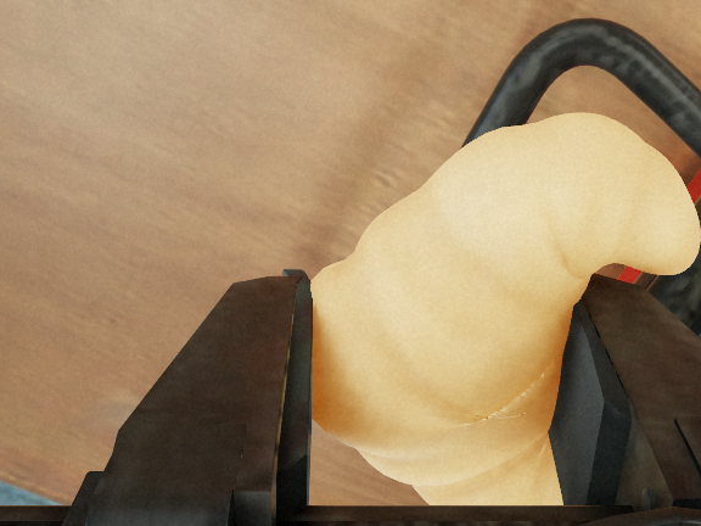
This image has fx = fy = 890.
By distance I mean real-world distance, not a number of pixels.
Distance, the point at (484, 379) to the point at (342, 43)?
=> 12.6 centimetres
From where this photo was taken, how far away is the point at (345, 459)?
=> 27.6 centimetres
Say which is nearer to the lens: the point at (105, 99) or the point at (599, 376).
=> the point at (599, 376)
